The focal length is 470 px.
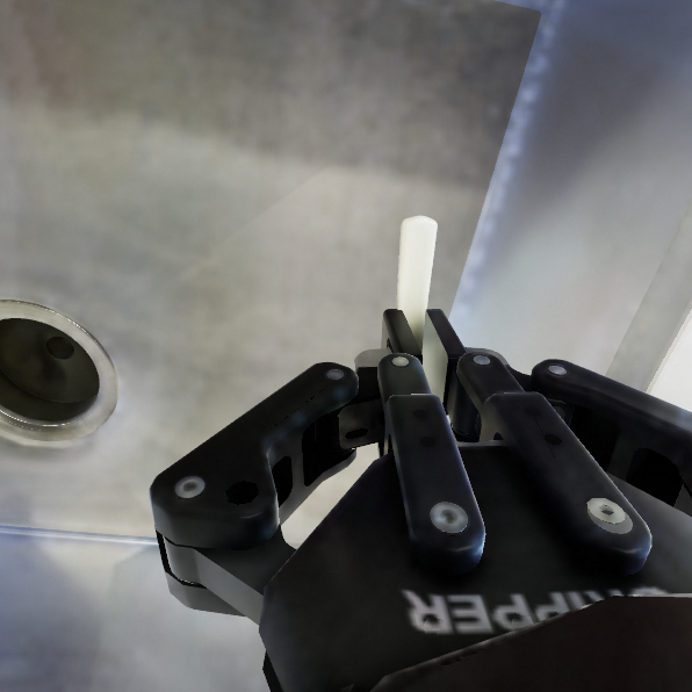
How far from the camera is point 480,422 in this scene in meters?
0.129

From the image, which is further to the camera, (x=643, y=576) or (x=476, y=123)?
(x=476, y=123)

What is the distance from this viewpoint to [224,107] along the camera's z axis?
24.0 centimetres

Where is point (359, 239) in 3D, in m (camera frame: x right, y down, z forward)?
(0.008, -0.064, 0.278)

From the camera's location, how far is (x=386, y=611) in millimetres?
67

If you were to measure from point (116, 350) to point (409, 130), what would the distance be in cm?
23.1

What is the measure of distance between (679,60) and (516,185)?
10.1 centimetres

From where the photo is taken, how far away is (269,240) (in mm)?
278

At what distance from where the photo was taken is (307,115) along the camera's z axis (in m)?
0.244

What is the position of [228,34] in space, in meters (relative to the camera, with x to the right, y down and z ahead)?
(-0.058, -0.152, 0.223)

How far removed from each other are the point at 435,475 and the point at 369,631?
1.05 inches

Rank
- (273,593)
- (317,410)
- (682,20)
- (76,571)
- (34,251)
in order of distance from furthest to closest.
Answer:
(76,571), (34,251), (682,20), (317,410), (273,593)

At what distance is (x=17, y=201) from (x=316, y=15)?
19.2cm

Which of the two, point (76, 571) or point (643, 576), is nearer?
point (643, 576)

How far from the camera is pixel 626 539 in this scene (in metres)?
0.071

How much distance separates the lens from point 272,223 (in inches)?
10.76

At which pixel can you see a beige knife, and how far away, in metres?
[413,283], 0.161 metres

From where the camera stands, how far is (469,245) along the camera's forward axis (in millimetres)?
281
